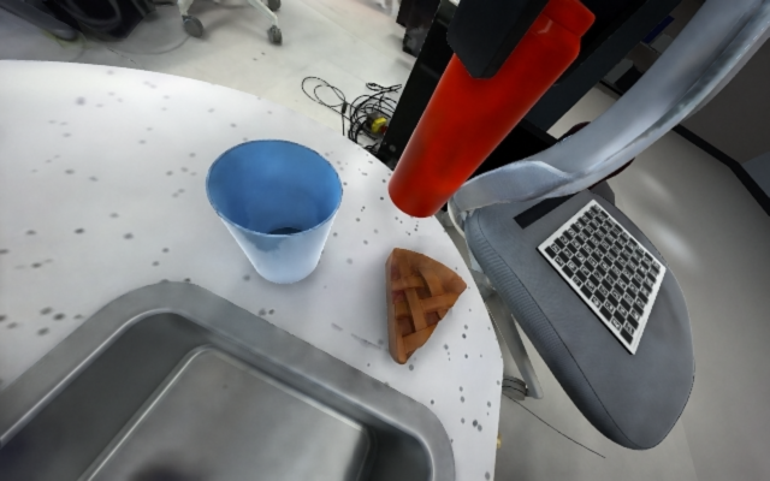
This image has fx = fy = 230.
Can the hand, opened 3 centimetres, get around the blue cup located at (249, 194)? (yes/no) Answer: No.
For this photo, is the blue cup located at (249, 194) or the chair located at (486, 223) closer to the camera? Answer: blue cup
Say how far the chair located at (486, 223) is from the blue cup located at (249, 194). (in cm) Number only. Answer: 38.6
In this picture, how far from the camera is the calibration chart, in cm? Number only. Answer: 40.9
